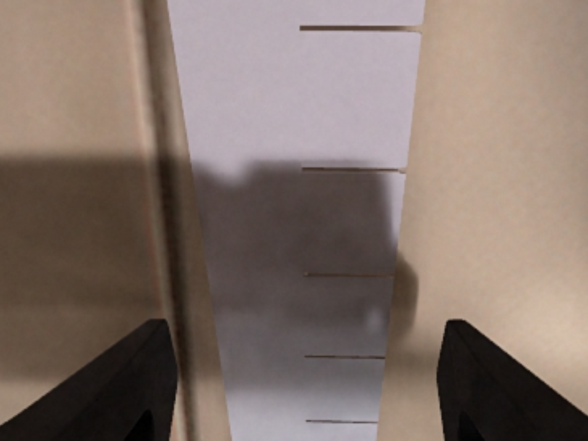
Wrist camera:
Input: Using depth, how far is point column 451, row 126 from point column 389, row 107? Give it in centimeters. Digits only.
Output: 1.2
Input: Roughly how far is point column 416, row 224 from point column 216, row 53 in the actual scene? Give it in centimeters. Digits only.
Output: 4.3
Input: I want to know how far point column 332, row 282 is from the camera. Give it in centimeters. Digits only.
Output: 9.4
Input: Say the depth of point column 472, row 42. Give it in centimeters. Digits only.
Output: 7.6
